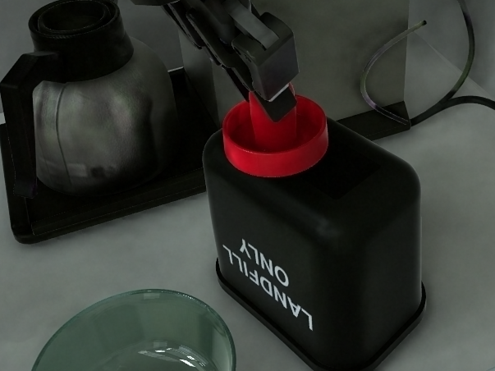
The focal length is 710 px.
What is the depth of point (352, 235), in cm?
48.7
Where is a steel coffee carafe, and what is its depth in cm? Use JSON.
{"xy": [91, 80], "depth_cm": 68.9}
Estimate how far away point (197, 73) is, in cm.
79.8
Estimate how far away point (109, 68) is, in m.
0.695
